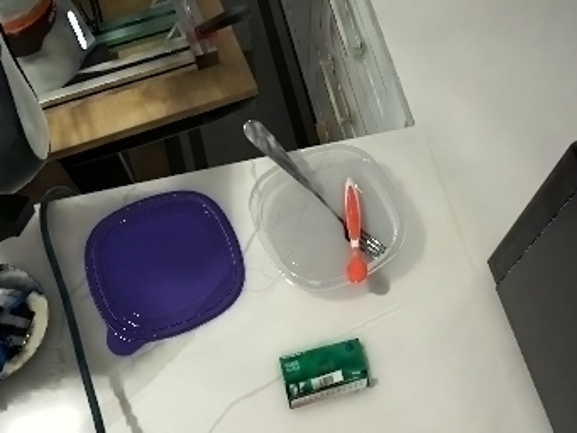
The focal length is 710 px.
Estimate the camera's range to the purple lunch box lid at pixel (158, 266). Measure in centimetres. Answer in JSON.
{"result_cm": 86.4}
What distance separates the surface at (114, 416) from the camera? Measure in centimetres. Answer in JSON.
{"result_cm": 80.2}
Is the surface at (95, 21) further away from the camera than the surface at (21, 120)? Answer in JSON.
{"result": true}
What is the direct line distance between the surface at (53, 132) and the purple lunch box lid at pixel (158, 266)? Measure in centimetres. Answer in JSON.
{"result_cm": 40.4}
